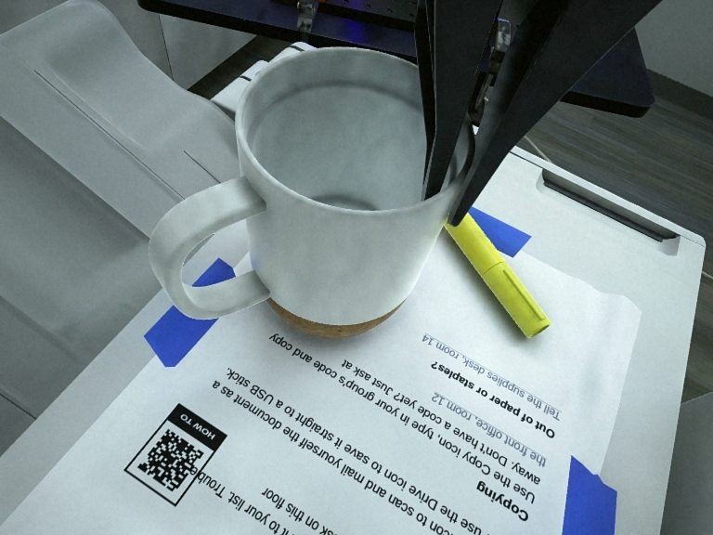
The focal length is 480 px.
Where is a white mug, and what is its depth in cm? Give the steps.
Location: (301, 124)
Opposite edges: (254, 304), (410, 62)
Size in pixels = √((410 − 254)² + (304 − 62)²) = 288 px
True size ≈ 12.3 cm
Distance from the camera = focal length × true size ÷ size in pixels = 480 × 12.3 ÷ 288 = 20.5 cm
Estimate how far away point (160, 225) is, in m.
0.161
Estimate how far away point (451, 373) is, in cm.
25.5
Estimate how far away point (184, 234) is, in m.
0.157
